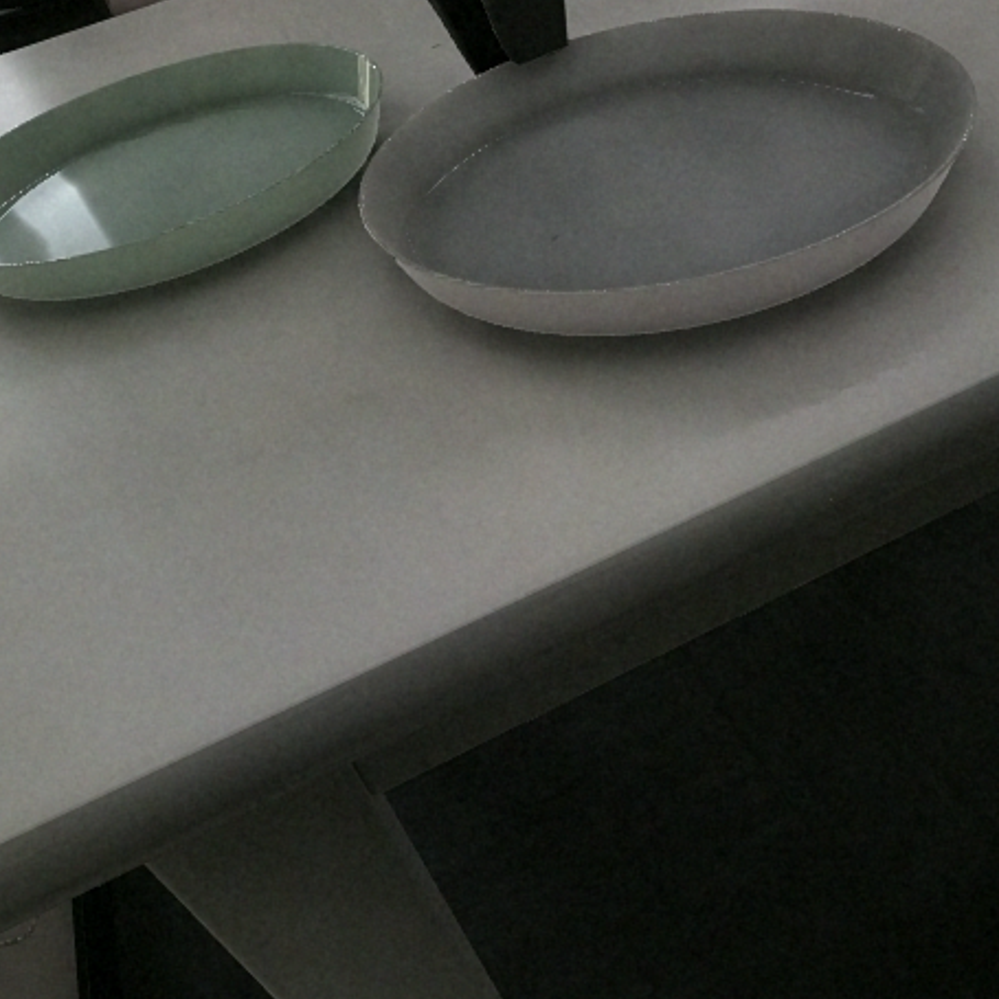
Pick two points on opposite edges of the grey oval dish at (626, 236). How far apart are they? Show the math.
Actual span ≈ 18.2 cm
Edges: (369, 234), (976, 112)
Span in the image = √((976 - 369)² + (234 - 112)²) = 619 px
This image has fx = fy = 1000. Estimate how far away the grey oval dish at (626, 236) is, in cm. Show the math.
Distance = focal length · actual span / span in the image = 1000 · 18.2 / 619 = 29.4 cm
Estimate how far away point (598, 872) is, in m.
0.927
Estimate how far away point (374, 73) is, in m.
0.396
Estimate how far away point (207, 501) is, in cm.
24.9
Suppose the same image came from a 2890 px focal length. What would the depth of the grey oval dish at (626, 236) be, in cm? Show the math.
Distance = focal length · actual span / span in the image = 2890 · 18.2 / 619 = 85.0 cm
